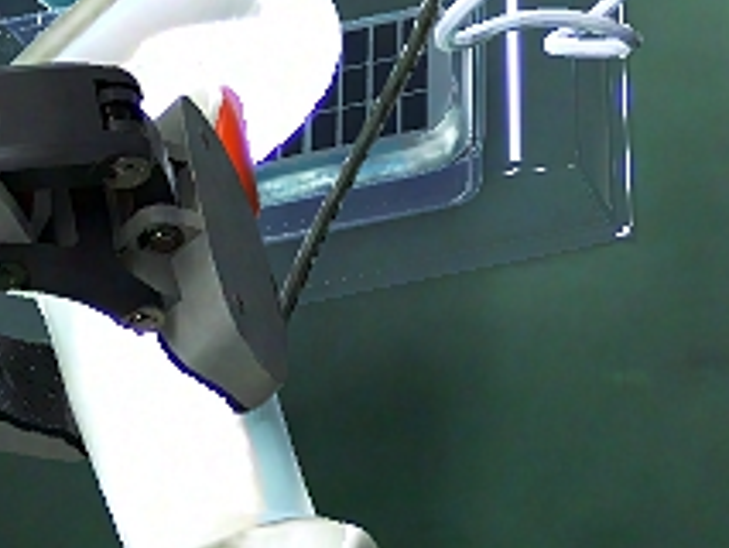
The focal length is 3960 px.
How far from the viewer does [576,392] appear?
3.110 feet

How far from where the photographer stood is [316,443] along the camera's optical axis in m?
0.962

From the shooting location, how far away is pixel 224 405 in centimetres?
78.0

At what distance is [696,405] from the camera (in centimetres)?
93.4

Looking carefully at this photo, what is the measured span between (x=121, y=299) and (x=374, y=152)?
269 mm

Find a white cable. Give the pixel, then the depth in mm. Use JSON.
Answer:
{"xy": [628, 42], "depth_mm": 837}

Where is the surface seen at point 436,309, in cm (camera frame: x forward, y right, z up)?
(98.1, 1.8, -0.9)

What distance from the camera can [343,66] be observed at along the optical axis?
40.42 inches

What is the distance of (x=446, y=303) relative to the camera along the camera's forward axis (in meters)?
0.981

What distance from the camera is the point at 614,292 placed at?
38.05 inches

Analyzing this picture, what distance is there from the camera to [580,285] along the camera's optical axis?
0.971 metres

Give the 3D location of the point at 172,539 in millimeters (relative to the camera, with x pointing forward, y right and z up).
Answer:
(765, -37, -51)

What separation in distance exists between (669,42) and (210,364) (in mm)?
296

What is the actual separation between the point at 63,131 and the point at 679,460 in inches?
9.71
